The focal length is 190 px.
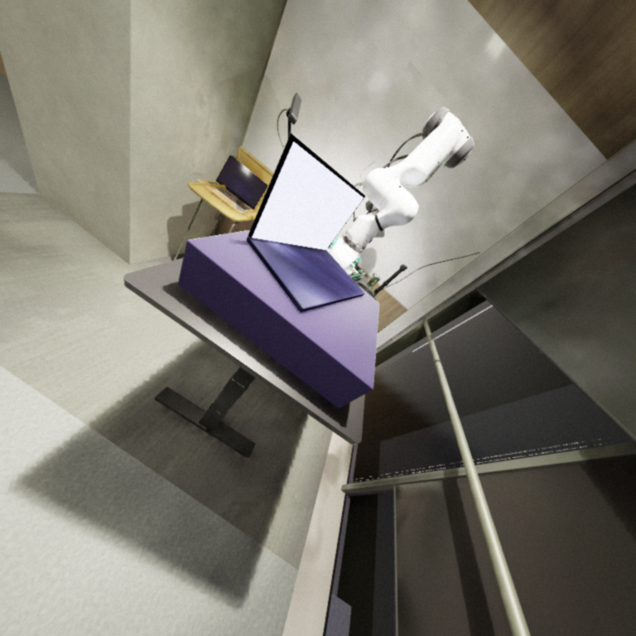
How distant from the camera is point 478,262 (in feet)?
4.391

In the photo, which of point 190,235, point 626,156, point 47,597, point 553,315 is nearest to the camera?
point 47,597

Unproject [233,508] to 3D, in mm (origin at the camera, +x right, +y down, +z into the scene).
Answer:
(-420, 953, 945)

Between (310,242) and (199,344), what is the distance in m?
1.155

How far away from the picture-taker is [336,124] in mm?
1220

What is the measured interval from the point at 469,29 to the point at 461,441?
192.1 cm

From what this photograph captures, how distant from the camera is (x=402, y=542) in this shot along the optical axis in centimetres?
84.2

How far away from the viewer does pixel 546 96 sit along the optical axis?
3.049ft

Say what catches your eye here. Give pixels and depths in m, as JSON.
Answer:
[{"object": "yellow chair", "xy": [231, 212], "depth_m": 1.207}, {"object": "laptop", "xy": [300, 264], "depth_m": 0.532}]

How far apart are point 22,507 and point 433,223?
2336 millimetres

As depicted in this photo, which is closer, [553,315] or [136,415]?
[553,315]

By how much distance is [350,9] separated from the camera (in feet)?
3.240

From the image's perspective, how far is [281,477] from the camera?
113.8 centimetres

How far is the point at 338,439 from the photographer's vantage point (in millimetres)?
1508

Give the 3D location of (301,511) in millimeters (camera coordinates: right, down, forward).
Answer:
(-98, 1118, 1094)

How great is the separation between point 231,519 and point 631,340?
172.7 centimetres

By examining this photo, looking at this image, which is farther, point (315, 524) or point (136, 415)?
point (315, 524)

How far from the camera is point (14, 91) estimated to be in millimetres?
995
